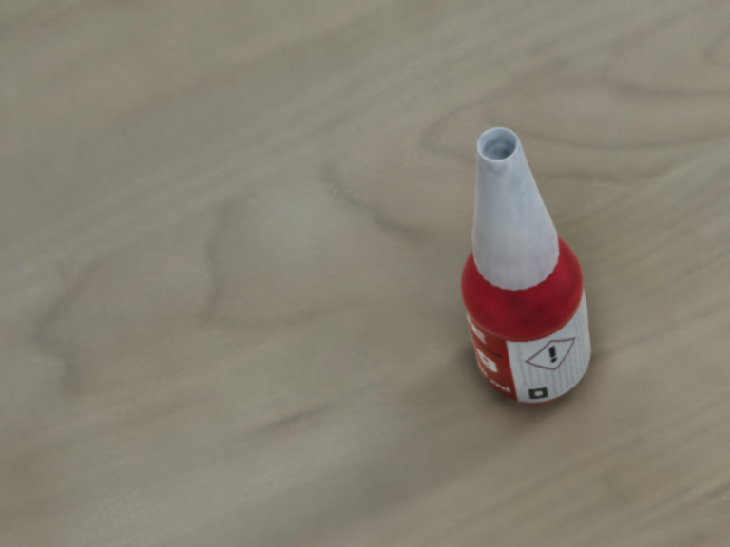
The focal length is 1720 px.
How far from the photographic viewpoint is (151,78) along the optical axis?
47.5cm

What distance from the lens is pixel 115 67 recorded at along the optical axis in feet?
1.573

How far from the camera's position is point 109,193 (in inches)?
18.00

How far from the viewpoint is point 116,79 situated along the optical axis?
1.566 feet

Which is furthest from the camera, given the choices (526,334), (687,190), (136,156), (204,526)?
(136,156)

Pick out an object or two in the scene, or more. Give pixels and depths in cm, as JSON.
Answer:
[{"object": "red bottle", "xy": [520, 338], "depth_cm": 37.6}]

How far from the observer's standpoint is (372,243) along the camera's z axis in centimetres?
43.6

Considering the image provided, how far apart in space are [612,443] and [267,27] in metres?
0.159

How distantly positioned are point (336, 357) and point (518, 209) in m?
0.090

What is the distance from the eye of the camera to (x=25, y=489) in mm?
415

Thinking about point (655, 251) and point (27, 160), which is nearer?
point (655, 251)

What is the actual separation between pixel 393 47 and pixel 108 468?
14.0 centimetres

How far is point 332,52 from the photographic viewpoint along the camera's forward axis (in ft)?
1.544

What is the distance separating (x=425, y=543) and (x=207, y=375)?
71 millimetres

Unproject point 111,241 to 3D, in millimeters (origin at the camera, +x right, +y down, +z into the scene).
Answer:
(-66, -8, 449)

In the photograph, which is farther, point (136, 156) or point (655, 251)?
point (136, 156)

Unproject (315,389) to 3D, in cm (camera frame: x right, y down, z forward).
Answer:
(-1.2, 2.8, 41.7)

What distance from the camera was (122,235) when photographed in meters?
0.449
